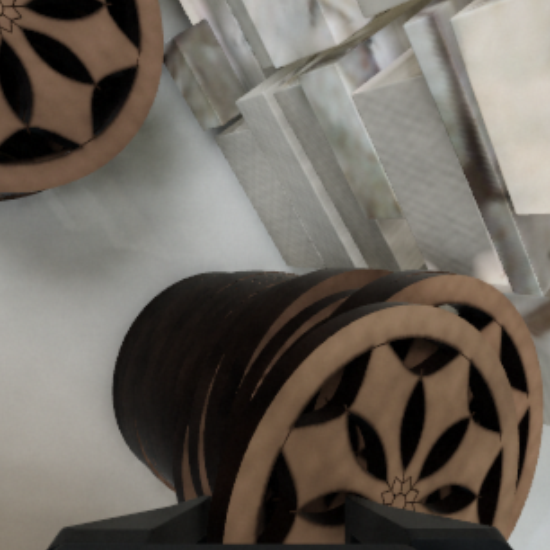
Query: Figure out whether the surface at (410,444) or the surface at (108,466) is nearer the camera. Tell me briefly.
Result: The nearer one is the surface at (410,444).
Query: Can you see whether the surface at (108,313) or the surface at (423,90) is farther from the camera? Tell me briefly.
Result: The surface at (108,313) is further away.
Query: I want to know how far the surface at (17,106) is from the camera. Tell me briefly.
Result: Approximately 9 inches.
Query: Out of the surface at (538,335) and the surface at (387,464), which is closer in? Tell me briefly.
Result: Pretty sure it's the surface at (387,464).
